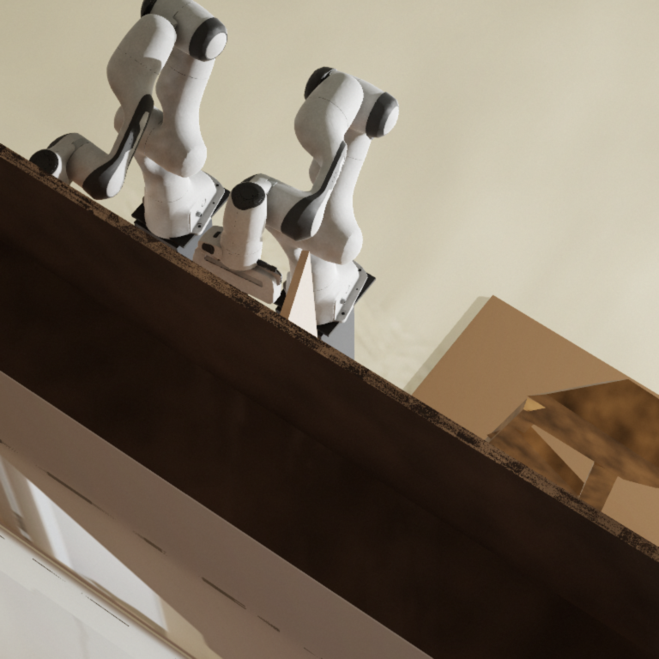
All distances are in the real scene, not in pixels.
<question>How far is the spot at <330, 284> to the spot at <148, 154>? Round it.</question>
<answer>Somewhere around 53 centimetres.</answer>
<question>I need to know: is the spot at <208, 68> over 630 centimetres from the camera? Return a boolean.</question>
<answer>False</answer>
<question>How far away does the spot at <63, 144> sit from the point where this was shot? Round it.</question>
<answer>Roughly 402 centimetres from the viewpoint.</answer>
